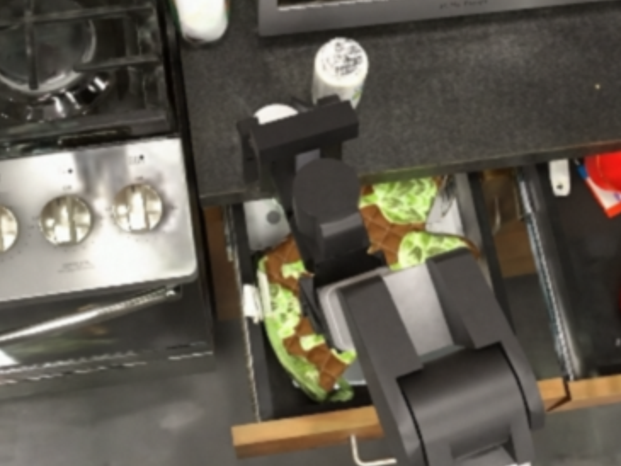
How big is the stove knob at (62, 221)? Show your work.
True size ≈ 5.2 cm
Opposite edges: (39, 221), (94, 221)
Apparent size = 94 - 39 = 55 px
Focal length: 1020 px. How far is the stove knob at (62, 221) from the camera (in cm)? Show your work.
Distance = focal length × true size / apparent size = 1020 × 5.2 / 55 = 96.4 cm
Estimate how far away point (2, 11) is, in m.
1.068
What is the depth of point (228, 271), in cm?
146.1
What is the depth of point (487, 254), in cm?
111.2
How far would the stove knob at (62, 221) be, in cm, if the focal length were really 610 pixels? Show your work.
Distance = focal length × true size / apparent size = 610 × 5.2 / 55 = 57.7 cm
